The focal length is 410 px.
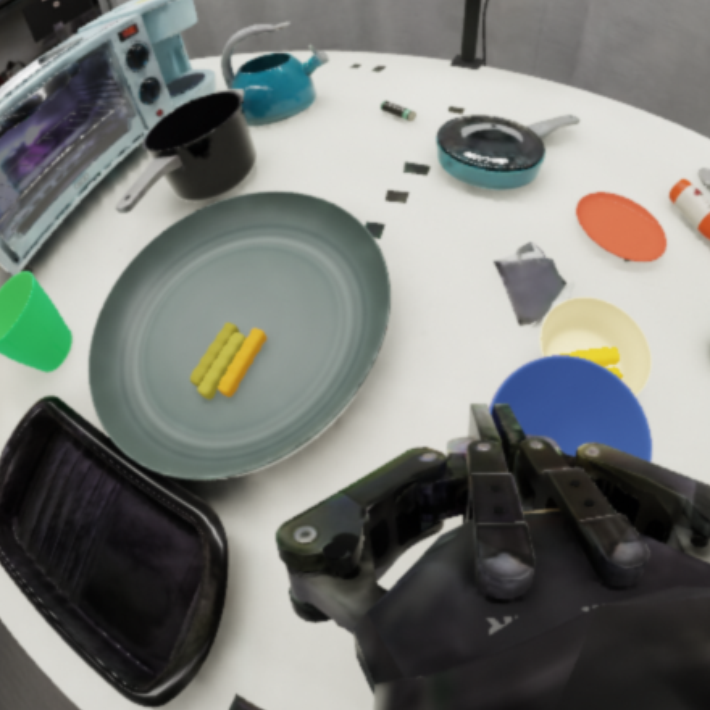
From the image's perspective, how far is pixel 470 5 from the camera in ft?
1.448

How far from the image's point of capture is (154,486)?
23.3cm

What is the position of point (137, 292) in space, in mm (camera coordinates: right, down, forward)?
(-198, -56, 336)

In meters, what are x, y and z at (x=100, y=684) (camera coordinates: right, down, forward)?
(-0.202, 0.240, 0.196)

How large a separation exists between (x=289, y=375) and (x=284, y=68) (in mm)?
413

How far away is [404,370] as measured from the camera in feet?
0.934

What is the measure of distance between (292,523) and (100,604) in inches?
10.37

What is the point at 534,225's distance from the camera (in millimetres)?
337

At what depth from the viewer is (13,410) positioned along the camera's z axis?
1.057 feet

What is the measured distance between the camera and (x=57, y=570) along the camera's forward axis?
24.0 centimetres

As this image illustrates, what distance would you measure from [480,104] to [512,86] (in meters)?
0.092

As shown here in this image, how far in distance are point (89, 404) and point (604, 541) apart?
37.5 centimetres

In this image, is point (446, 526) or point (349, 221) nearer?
point (446, 526)

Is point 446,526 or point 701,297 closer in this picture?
point 446,526

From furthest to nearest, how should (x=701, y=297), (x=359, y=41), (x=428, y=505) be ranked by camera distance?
(x=359, y=41) → (x=701, y=297) → (x=428, y=505)

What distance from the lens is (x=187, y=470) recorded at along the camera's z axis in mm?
244

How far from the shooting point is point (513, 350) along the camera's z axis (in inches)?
11.01
